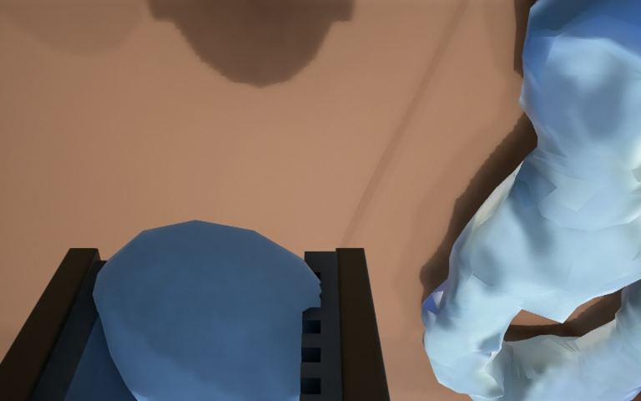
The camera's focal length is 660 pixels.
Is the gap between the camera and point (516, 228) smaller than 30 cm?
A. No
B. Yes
B.
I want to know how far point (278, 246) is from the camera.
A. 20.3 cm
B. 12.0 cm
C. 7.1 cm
C.
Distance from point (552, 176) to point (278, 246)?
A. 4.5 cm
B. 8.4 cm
B.
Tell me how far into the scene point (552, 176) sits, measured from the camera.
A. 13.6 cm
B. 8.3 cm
A.
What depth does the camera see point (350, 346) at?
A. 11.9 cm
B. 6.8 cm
B.
